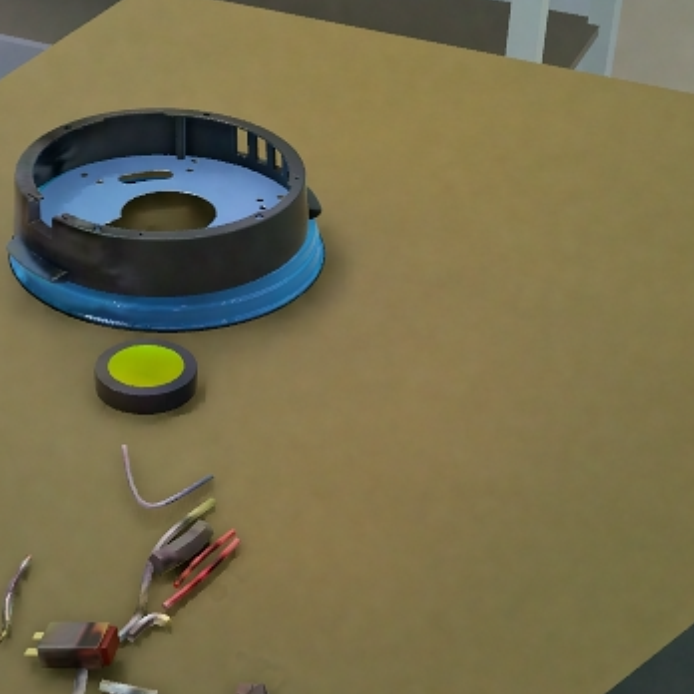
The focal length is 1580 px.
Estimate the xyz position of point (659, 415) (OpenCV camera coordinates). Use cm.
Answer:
(21.0, 4.6, 106.1)

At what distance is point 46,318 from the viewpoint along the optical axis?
112.3cm

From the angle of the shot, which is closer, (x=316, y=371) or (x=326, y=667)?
(x=326, y=667)

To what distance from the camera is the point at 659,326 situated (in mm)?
1159

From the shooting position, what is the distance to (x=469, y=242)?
1251 mm

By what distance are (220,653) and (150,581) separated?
0.070m

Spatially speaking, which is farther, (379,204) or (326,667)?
(379,204)

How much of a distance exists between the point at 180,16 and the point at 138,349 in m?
0.658

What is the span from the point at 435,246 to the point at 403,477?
0.990 feet

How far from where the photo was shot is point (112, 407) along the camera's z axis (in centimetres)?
103.3

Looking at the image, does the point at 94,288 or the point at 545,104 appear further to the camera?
the point at 545,104

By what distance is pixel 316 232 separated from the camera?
121.3 centimetres

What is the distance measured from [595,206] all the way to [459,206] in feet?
0.379

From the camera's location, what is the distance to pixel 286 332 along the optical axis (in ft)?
3.689

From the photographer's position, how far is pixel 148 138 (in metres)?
1.268

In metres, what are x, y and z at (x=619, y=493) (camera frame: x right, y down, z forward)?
(0.170, 0.092, 0.987)

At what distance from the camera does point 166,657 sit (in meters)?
0.848
